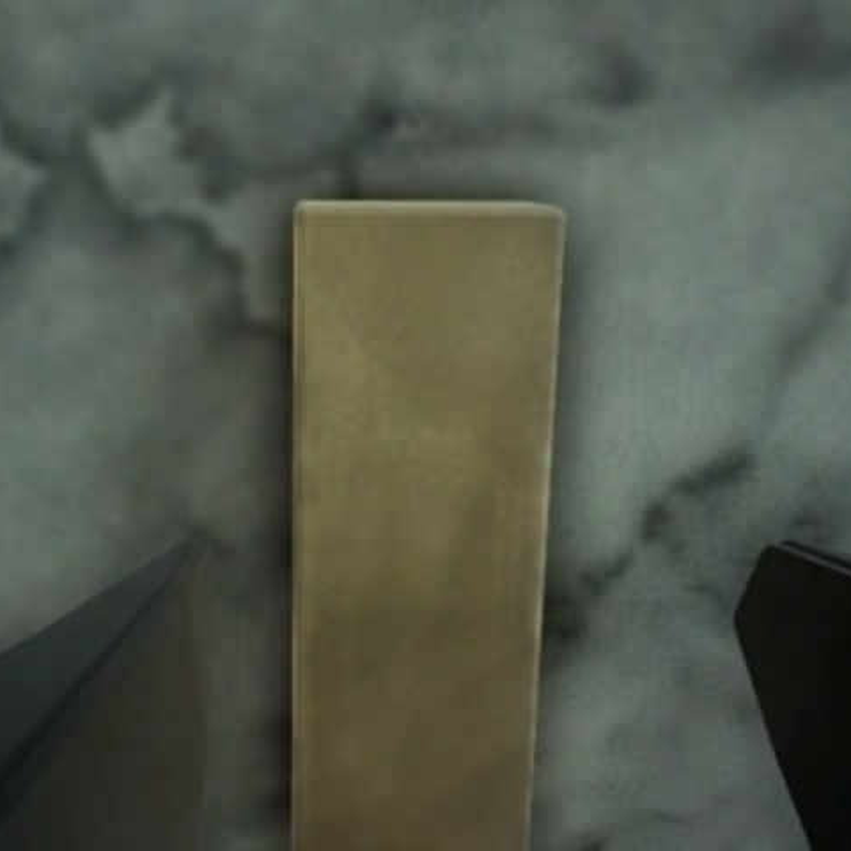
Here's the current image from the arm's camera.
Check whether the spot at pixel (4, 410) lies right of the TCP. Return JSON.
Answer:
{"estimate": false}
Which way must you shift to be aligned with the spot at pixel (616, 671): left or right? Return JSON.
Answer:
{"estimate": "right"}
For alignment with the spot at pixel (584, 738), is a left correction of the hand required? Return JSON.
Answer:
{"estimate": false}
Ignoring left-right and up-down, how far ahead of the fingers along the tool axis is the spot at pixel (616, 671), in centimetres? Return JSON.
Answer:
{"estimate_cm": 1.0}
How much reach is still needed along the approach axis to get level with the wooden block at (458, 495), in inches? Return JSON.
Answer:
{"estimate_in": 0.4}
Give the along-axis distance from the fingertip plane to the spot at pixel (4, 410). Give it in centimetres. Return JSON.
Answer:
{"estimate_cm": 2.5}
